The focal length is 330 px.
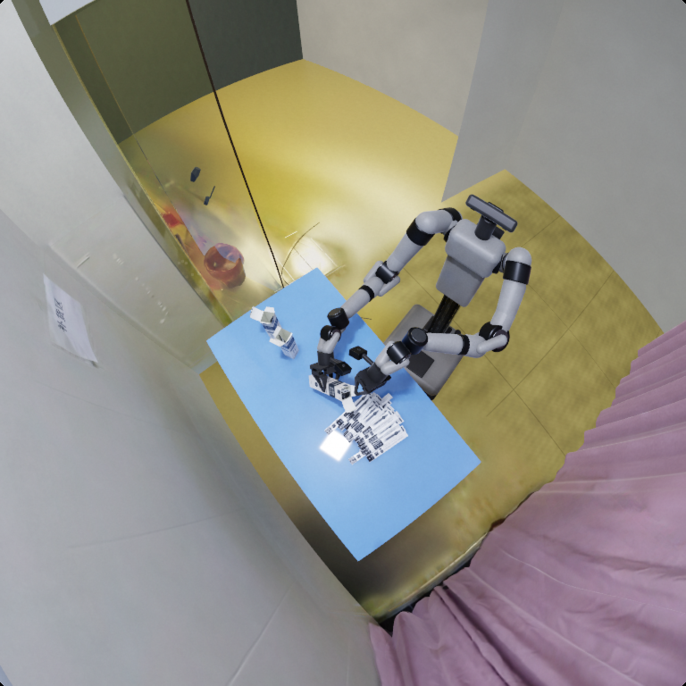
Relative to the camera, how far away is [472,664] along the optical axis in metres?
0.774

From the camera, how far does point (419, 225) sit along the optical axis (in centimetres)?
103.8

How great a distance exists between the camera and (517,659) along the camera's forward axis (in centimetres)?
66.1

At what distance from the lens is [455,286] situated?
1307mm

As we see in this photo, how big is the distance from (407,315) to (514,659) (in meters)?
1.996

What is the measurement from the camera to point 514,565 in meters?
1.267

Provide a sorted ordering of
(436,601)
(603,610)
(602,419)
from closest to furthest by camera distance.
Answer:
(603,610) < (436,601) < (602,419)

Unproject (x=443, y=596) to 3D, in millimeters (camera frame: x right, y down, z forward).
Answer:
(569, 1434, 1442)

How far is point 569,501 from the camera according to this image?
1.345 meters

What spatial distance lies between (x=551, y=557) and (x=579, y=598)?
38.7 centimetres

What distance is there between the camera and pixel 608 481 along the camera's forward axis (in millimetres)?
1200

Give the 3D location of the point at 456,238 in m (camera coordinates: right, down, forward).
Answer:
(0.388, -0.358, 1.051)

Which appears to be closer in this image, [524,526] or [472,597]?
[472,597]

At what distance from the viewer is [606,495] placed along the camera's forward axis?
42.92 inches

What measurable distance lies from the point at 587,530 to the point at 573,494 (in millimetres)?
360

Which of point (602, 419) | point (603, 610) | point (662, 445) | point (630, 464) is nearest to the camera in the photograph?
point (603, 610)

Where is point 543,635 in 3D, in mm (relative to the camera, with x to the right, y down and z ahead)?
(668, 975, 653)

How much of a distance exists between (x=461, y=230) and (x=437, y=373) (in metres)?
1.153

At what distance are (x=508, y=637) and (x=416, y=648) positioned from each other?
0.434 m

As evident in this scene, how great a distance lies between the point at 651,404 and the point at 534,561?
115.4cm

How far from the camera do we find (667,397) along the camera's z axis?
1.227 meters

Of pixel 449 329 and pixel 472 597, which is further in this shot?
pixel 449 329
